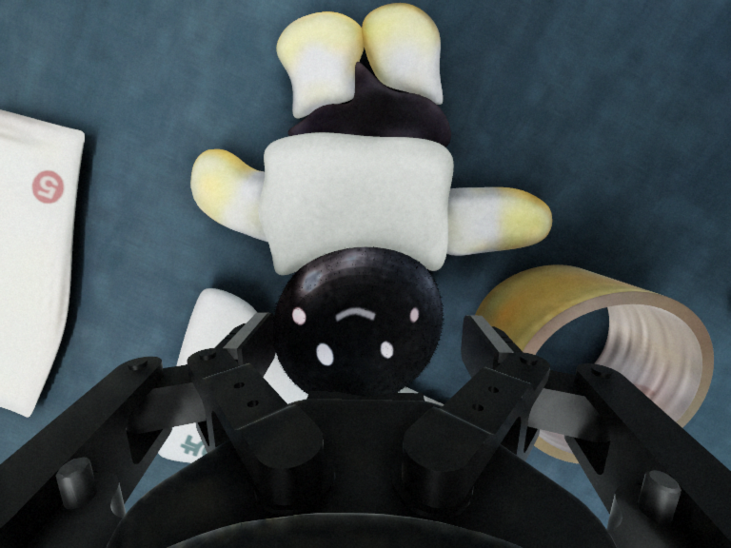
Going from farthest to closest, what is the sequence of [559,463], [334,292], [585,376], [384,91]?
[559,463] > [384,91] > [334,292] > [585,376]

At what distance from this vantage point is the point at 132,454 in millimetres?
90

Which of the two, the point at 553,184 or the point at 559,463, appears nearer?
the point at 553,184

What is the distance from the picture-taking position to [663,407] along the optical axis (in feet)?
0.515

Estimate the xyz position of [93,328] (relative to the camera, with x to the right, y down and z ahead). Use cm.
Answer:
(-17.2, 3.5, 20.7)

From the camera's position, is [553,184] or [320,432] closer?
[320,432]

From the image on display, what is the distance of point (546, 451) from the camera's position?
154 mm

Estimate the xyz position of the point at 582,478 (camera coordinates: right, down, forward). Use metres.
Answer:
(0.152, 0.142, 0.228)

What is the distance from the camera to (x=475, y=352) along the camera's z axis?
0.129 metres

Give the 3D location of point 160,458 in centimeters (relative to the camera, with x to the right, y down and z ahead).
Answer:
(-14.4, 13.0, 23.0)

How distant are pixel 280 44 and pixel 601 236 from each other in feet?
0.637

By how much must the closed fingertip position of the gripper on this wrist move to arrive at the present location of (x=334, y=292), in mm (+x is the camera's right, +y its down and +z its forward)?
(-13, -19, -30)

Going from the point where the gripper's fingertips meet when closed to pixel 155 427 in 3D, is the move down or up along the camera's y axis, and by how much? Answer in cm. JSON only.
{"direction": "down", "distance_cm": 2.0}

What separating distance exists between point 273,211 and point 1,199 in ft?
0.516

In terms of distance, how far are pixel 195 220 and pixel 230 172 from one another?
0.051m

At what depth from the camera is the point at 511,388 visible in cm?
7.9

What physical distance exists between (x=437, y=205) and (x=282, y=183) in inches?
2.60

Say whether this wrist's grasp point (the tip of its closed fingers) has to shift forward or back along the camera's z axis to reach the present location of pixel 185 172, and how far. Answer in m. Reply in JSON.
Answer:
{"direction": "forward", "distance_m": 0.028}

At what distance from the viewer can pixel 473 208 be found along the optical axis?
0.154 meters

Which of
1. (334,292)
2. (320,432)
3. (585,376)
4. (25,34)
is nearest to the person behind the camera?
(320,432)

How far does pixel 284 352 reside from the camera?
0.440ft

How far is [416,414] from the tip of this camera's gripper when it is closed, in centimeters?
7.7

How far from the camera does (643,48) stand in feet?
0.539

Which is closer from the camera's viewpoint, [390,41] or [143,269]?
[390,41]

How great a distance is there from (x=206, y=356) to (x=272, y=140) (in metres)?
0.125

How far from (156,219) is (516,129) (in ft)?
0.679

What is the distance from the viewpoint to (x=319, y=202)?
13.3 cm
